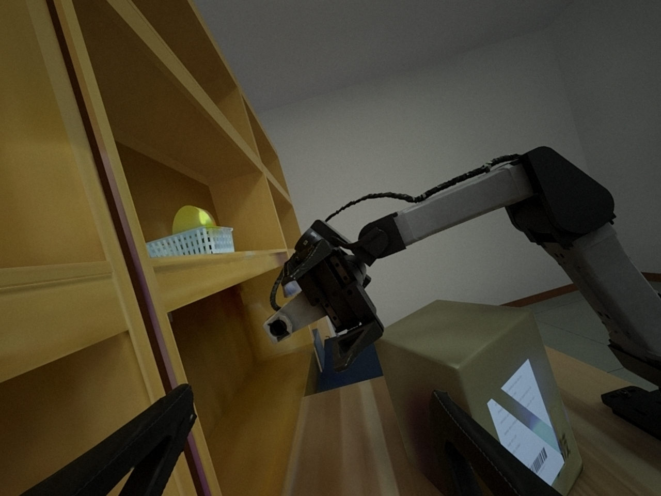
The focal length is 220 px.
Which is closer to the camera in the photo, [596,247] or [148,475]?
[148,475]

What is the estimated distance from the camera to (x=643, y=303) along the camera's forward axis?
281mm

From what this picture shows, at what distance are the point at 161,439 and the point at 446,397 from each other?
0.10 m

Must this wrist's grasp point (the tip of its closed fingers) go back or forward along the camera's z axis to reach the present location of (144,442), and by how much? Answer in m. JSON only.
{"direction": "back", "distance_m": 0.024}

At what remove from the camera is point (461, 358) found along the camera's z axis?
0.27 meters

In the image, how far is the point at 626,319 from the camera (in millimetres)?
287

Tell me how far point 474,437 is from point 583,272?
1.259 feet

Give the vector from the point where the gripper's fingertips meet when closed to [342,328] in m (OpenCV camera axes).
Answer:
(0.023, 0.049, 0.208)

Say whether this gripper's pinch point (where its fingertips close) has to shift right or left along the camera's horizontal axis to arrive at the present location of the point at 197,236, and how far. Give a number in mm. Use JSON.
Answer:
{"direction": "left", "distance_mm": 283}

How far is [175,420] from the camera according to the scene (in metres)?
0.07

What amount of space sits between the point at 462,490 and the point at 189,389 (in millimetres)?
96

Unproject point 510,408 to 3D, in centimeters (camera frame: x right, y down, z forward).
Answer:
(23.0, 20.4, 27.9)

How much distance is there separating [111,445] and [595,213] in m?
0.45

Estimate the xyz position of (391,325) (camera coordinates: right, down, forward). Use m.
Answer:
(0.119, 0.150, 0.425)

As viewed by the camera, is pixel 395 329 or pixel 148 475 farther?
pixel 395 329

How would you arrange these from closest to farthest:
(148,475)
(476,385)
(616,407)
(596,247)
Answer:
(148,475)
(476,385)
(596,247)
(616,407)

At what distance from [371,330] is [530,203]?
30.2 centimetres

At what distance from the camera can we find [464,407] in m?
0.26

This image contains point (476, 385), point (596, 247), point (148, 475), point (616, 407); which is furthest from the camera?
point (616, 407)

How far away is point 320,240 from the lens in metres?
0.26

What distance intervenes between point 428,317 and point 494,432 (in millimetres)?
174

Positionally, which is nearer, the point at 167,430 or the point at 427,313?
the point at 167,430

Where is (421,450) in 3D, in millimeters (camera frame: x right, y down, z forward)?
(150, 335, 363)

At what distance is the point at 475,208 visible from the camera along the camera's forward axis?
313mm

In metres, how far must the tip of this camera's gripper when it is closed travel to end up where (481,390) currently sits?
0.28

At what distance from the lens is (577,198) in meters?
0.27

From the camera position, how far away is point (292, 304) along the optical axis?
0.989ft
